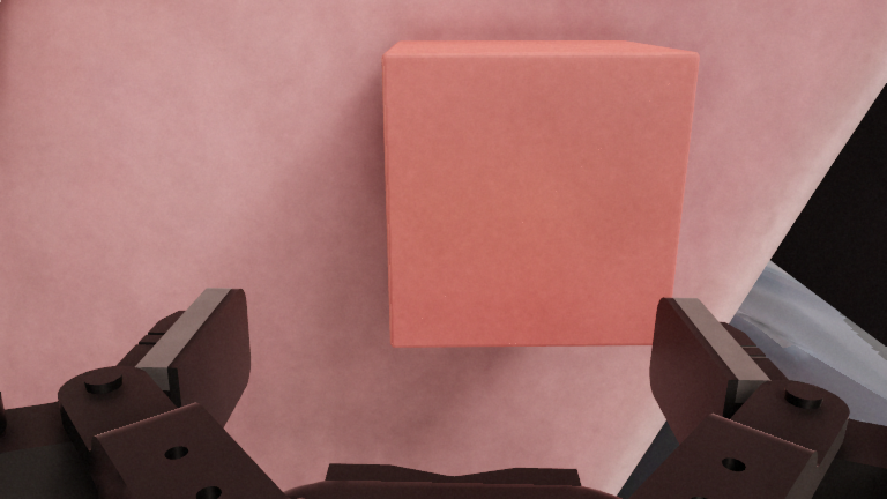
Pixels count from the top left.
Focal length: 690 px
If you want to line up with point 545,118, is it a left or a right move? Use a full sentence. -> In the photo, point 545,118 is found to the right of the gripper.
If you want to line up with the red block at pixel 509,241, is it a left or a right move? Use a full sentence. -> In the photo, the red block at pixel 509,241 is found to the right of the gripper.
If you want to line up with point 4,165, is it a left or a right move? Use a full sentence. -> In the photo, point 4,165 is found to the left of the gripper.
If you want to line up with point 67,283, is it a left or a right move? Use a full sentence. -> In the photo, point 67,283 is found to the left of the gripper.
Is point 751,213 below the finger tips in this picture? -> No.
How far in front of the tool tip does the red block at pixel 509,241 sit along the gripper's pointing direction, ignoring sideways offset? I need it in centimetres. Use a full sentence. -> In the gripper's forward direction, the gap from the tips to the red block at pixel 509,241 measures 2.2 cm.
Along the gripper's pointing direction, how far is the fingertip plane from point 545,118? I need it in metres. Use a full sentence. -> The axial distance from the jaws to point 545,118 is 0.022 m.
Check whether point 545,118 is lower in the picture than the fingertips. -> No.
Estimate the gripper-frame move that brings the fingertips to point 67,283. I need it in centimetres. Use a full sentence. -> It's 13.3 cm left, 2.4 cm down and 8.6 cm forward in the gripper's frame.
